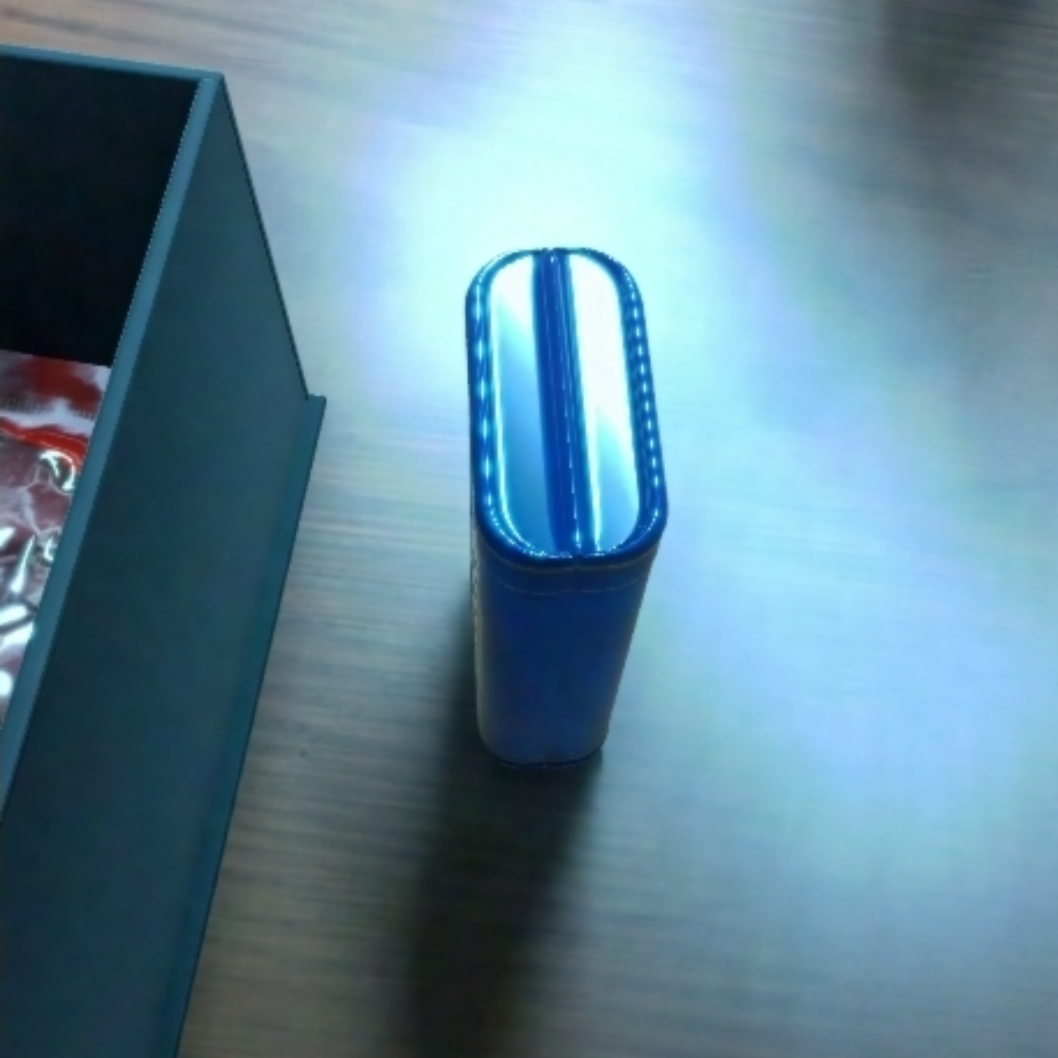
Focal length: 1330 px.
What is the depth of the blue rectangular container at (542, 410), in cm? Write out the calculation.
Real size ~ 2.2 cm
Edges: (470, 509), (668, 505)
Size in pixels = sqrt((668 - 470)**2 + (509 - 505)**2) = 198 px
Depth = focal length * real size / size in pixels = 1330 * 2.2 / 198 = 14.8 cm
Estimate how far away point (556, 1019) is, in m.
0.195
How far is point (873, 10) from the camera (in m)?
0.298
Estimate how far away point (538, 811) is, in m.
0.209
